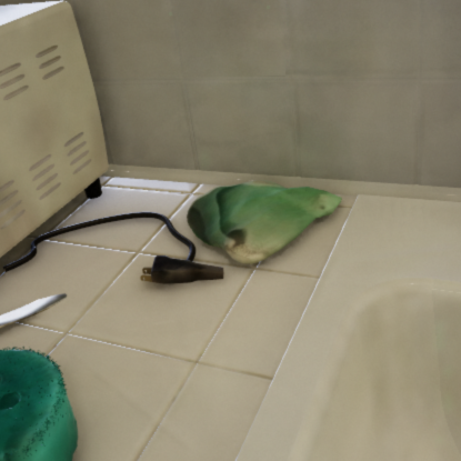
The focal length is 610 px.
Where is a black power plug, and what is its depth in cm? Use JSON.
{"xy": [191, 271], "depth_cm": 48.8}
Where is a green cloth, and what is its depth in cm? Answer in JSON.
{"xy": [222, 221], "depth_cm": 53.6}
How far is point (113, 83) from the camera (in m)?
0.644
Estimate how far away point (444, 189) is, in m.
0.544
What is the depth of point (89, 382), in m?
0.410
